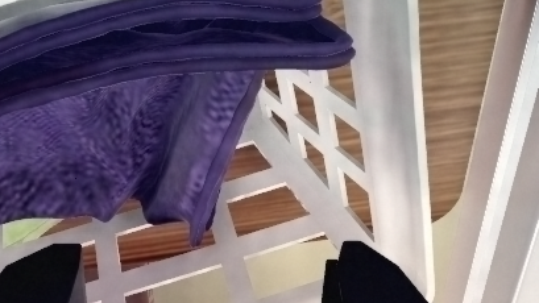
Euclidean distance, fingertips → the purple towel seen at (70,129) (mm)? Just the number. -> 61
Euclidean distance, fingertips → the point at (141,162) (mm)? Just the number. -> 62
